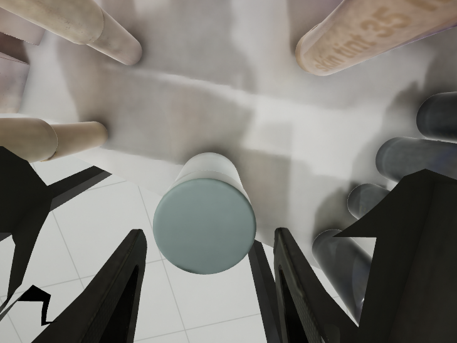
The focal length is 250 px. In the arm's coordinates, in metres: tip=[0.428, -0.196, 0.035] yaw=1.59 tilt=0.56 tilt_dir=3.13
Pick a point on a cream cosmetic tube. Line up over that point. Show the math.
Cream cosmetic tube: at (113, 46)
Where the gripper would land: (211, 196)
Error right in the image ≈ -0.044 m
Error up in the image ≈ 0.087 m
Image right, in the arm's axes = (cos(yaw), sin(yaw)) = (cos(1.59), sin(1.59)) = (-0.019, 1.000)
Image up, in the arm's axes = (-sin(yaw), cos(yaw)) = (-1.000, -0.019)
Move = error right * image right + error up * image up = -0.044 * (-0.019, 1.000) + 0.087 * (-1.000, -0.019) = (-0.086, -0.046) m
Goal = tip + move = (0.428, -0.196) + (-0.086, -0.046) = (0.342, -0.242) m
Length of the move = sqrt((-0.086)^2 + (-0.046)^2) = 0.098 m
Lined up to begin with (within 0.02 m)? 0.098 >= 0.02, so no
